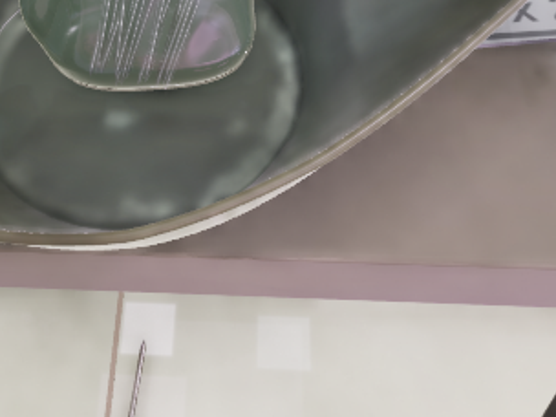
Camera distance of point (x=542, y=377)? approx. 30.0 centimeters
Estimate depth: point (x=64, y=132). approx. 25.4 centimeters
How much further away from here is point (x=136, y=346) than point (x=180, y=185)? approx. 3.9 centimeters
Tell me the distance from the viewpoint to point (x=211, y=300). approx. 30.1 centimeters
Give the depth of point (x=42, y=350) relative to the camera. approx. 28.1 centimeters
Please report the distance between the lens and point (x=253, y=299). approx. 30.3 centimeters
